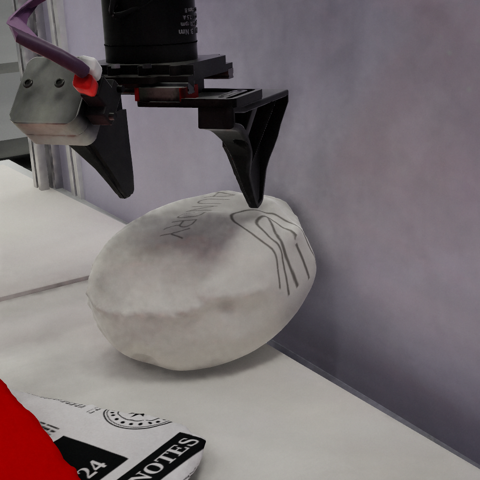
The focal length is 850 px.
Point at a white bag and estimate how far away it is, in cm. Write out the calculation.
Location: (215, 284)
Edges: (97, 326), (305, 236)
Apparent size = sqrt((305 - 97)**2 + (326 - 236)**2) = 227 px
Physical size ~ 15.3 cm
Distance from the camera = focal length * physical size / apparent size = 850 * 15.3 / 227 = 57.3 cm
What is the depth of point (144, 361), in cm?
57.4
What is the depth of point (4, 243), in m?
0.857
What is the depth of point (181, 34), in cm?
50.4
